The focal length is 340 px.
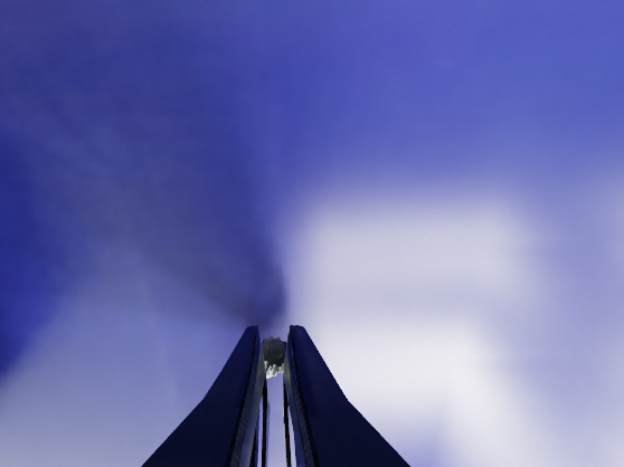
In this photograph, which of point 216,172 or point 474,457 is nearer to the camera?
point 216,172

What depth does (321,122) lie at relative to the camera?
80 millimetres

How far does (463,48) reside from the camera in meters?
0.08

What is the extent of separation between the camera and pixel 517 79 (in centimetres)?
8.1

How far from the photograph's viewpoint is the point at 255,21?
0.07 metres

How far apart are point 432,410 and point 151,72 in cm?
14.0

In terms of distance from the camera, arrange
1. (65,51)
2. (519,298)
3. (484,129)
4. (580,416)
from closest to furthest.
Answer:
(65,51) → (484,129) → (519,298) → (580,416)

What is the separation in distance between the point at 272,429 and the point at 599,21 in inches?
5.87

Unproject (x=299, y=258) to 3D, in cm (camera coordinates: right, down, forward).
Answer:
(-0.4, 0.7, 9.7)

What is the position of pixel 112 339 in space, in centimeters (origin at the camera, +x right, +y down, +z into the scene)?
(-6.3, 3.3, 10.4)

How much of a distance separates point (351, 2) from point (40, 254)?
101 mm

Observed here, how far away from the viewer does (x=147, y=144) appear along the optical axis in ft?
0.25

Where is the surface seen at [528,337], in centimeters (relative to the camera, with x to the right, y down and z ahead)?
(6.6, 3.2, 12.1)

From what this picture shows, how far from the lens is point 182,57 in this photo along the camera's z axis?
0.227 feet

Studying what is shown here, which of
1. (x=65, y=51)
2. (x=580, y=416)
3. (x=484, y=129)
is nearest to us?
(x=65, y=51)

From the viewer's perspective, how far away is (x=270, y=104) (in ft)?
0.25

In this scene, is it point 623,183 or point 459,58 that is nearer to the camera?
point 459,58

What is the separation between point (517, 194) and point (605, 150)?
0.071 feet

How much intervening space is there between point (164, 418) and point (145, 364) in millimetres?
27

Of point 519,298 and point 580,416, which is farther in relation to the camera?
point 580,416

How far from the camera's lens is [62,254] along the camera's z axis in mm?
88

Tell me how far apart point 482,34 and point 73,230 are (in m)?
0.11

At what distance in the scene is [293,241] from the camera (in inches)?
3.73
